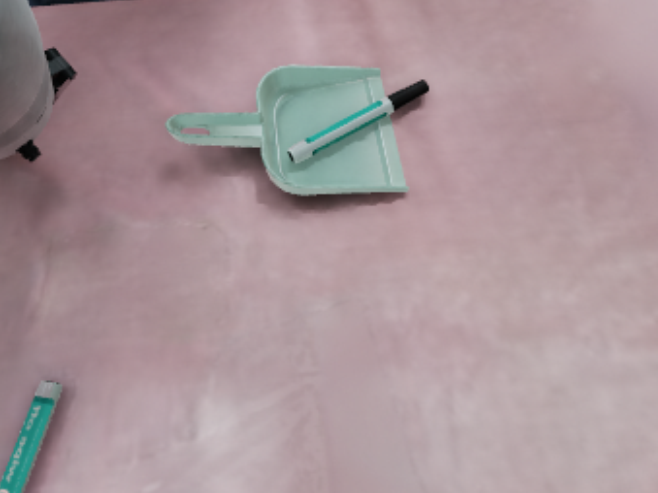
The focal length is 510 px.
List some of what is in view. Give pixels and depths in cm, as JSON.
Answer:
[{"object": "green dustpan", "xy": [305, 109], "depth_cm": 49.7}]

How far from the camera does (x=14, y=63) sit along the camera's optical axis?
0.606ft

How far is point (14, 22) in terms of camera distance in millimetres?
175

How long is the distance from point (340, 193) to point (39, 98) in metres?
0.25

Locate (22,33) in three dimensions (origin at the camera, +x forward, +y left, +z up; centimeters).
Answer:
(18.4, 11.3, 8.0)

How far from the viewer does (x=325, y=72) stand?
1.636 feet

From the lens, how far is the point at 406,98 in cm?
48.3

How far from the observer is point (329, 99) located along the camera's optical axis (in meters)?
0.50

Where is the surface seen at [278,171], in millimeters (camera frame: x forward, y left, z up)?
(469, 46, 73)

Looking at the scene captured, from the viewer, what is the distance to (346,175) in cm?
46.8

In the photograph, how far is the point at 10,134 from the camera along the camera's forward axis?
0.26 m

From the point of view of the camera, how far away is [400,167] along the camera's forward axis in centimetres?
47.1
